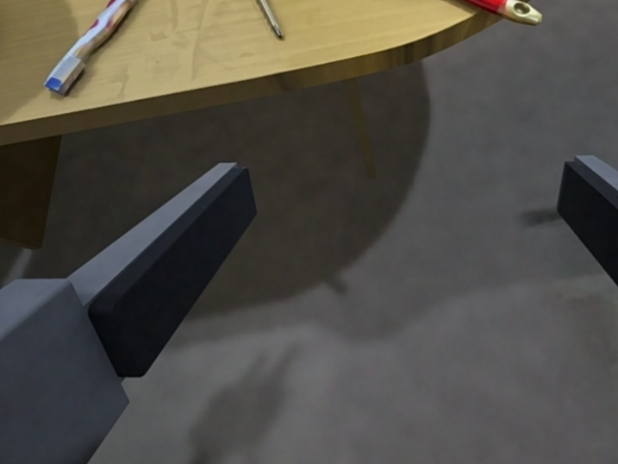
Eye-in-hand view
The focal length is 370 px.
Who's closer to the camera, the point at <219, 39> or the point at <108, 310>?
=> point at <108, 310>
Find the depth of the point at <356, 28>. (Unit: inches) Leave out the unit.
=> 11.9
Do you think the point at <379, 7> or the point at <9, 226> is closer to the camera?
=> point at <379, 7>
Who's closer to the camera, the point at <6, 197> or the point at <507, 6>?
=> point at <507, 6>
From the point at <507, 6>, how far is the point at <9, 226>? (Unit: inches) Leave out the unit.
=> 52.8
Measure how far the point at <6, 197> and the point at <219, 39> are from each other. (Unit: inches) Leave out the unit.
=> 44.3
